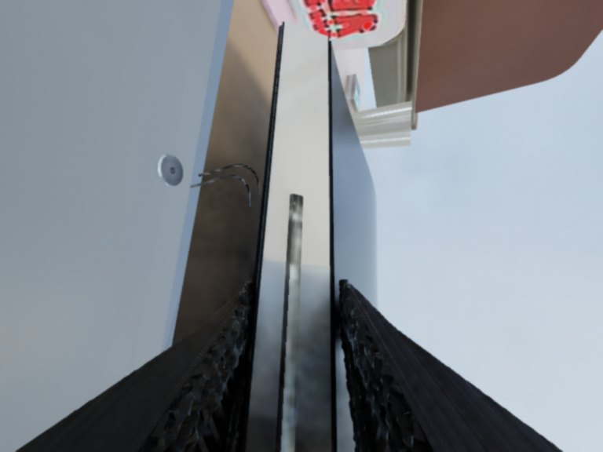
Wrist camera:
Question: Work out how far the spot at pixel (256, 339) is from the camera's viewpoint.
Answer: Somewhere near 0.078 meters.

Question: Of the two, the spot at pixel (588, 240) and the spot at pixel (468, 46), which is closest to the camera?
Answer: The spot at pixel (468, 46) is nearer.

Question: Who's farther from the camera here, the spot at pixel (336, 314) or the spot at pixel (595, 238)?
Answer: The spot at pixel (595, 238) is deeper.

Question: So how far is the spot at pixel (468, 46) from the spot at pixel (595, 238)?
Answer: Approximately 1.633 meters.

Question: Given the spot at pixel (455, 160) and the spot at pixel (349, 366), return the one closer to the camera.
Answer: The closer one is the spot at pixel (349, 366).

